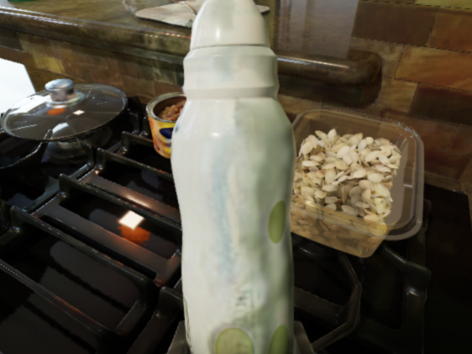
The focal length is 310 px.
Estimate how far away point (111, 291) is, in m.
0.334
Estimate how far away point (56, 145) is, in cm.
52.5
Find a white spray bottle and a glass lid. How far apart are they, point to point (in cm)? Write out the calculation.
White spray bottle: at (226, 161), depth ~ 10.7 cm
Glass lid: at (65, 118), depth ~ 47.1 cm
Offset across the image ~ 26.7 cm
Depth offset = 47.1 - 10.7 = 36.4 cm
Distance = sqrt(offset across the image**2 + depth offset**2) = sqrt(26.7**2 + 36.4**2) = 45.1 cm
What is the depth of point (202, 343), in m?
0.129
